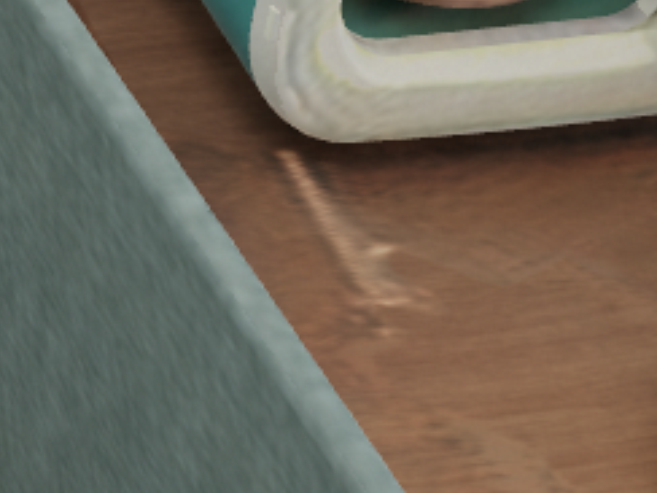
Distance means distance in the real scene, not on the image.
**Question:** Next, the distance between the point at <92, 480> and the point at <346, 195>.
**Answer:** 164 millimetres

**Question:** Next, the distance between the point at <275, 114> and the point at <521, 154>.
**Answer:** 64 millimetres

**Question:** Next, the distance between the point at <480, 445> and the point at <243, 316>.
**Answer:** 209 millimetres

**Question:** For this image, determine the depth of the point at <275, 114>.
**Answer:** 1131 millimetres

